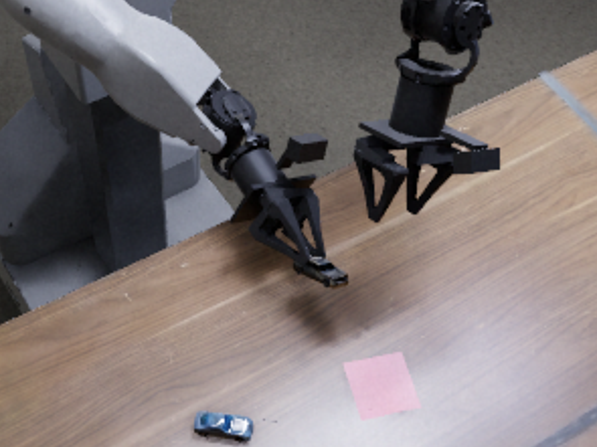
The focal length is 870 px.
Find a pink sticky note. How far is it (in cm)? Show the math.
Position in the image: (383, 385)
Opposite edges: (352, 392), (410, 378)
Apparent span = √((410 - 352)² + (392 - 378)²) = 60 px
True span ≈ 7.5 cm
Distance = focal length · true span / apparent span = 870 · 7.5 / 60 = 108.8 cm
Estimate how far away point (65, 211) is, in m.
1.801
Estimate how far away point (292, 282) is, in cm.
112.4
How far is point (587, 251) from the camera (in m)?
1.161
